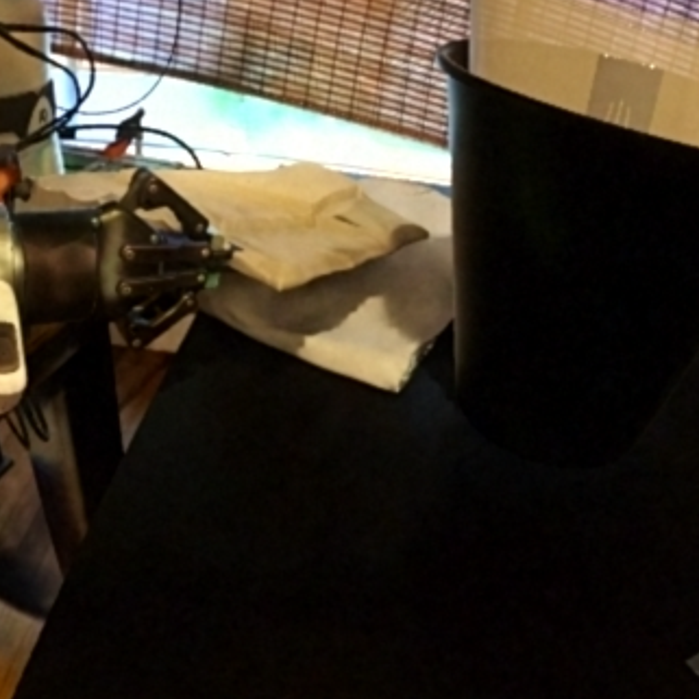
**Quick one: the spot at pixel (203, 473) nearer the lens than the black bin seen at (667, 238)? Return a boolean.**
false

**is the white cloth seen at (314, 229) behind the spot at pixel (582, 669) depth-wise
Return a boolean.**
true

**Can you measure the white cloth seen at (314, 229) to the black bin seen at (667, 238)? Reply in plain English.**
The distance from the white cloth seen at (314, 229) to the black bin seen at (667, 238) is 31.7 cm.

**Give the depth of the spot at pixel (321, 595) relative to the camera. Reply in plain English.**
Judging by eye, the spot at pixel (321, 595) is 42.3 cm from the camera.

